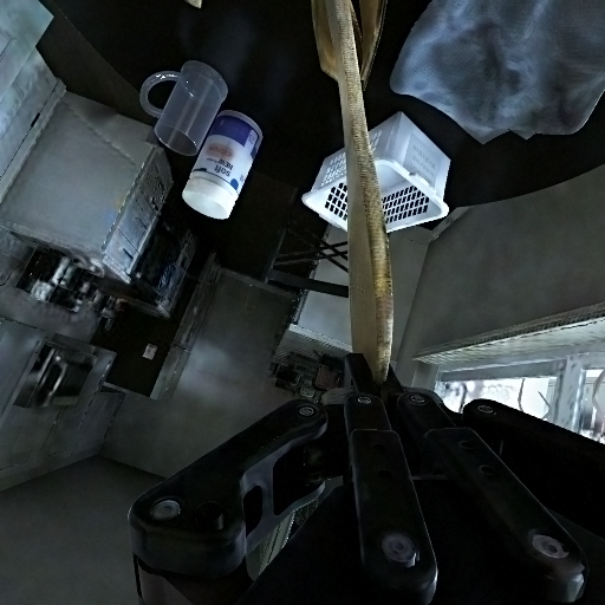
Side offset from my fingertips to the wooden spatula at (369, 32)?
1.3 inches right
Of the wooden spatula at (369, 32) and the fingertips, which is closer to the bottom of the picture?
the fingertips
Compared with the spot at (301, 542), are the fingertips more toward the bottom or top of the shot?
top
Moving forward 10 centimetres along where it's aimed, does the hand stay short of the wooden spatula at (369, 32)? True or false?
true
